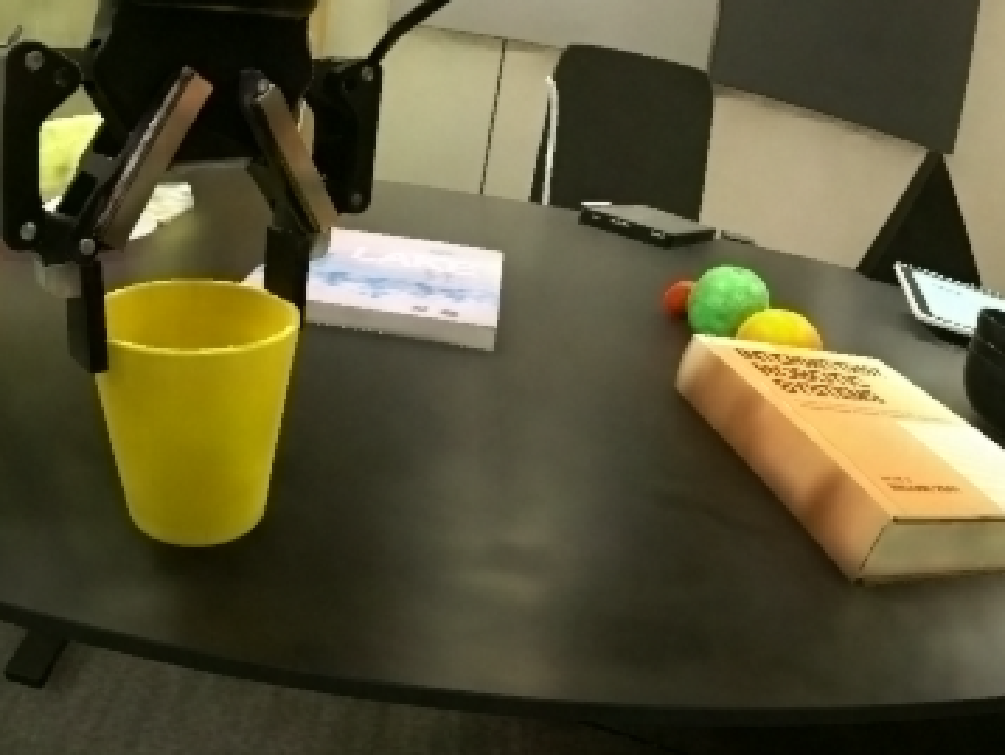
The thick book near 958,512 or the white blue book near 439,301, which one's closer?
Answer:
thick book
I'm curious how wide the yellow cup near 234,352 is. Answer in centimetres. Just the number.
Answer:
6.4
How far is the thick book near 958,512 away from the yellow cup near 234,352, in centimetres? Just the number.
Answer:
35.8
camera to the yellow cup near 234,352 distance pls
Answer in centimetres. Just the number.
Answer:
23.2
